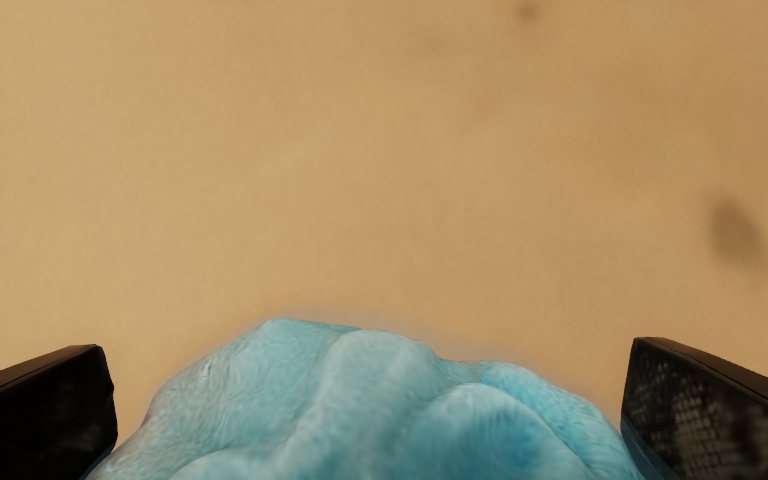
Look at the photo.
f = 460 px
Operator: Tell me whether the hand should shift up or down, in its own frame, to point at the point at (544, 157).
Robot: Up.
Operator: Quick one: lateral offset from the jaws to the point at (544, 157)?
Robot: Right 53 mm.
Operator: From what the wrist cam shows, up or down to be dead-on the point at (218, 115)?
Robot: Up.
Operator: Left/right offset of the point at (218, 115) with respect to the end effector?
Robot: Left 49 mm.
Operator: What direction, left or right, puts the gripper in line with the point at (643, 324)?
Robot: Right.
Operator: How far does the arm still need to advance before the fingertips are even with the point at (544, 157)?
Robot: 68 mm.
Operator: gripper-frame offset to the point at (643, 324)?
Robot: Right 82 mm / down 13 mm / forward 50 mm.
